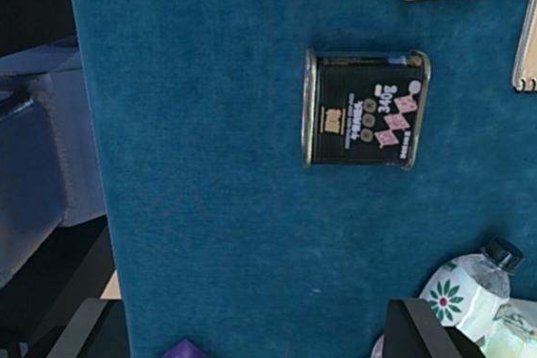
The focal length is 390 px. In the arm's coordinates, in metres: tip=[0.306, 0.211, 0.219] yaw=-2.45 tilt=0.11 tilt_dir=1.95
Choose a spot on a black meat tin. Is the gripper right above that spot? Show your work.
Black meat tin: pixel (340, 127)
Spot straight below the gripper: (271, 62)
Error right in the picture ≈ 0.056 m
Error up in the picture ≈ -0.041 m
Picture right, in the arm's axes = (cos(yaw), sin(yaw)) = (cos(-2.45), sin(-2.45)) = (-0.770, -0.638)
Picture up, in the arm's axes = (-sin(yaw), cos(yaw)) = (0.638, -0.770)
Move = error right · picture right + error up · picture up = 0.056 · (-0.770, -0.638) + (-0.041) · (0.638, -0.770) = (-0.069, -0.004) m
New position = tip + move = (0.306, 0.211) + (-0.069, -0.004) = (0.237, 0.207) m
Distance to move = √((-0.069)² + (-0.004)²) = 0.069 m
Lined up (within 0.02 m)? 0.069 ≥ 0.02, so no
